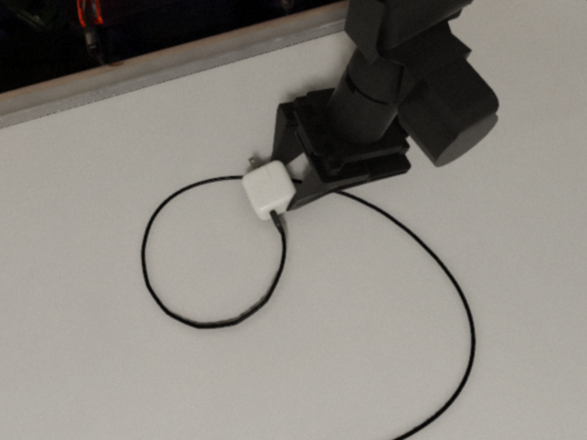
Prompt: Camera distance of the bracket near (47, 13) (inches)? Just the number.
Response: 30.4

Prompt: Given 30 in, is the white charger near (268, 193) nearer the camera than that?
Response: Yes.

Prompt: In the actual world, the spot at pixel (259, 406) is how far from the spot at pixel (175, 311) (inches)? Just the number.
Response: 4.8

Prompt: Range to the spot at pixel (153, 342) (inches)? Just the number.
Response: 23.0

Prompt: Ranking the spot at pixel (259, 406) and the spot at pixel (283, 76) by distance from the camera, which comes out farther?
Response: spot at pixel (283, 76)

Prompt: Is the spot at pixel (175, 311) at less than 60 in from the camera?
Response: Yes.

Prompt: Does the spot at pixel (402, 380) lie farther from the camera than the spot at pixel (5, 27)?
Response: No.

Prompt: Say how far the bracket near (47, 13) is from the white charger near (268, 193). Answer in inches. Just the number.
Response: 16.0

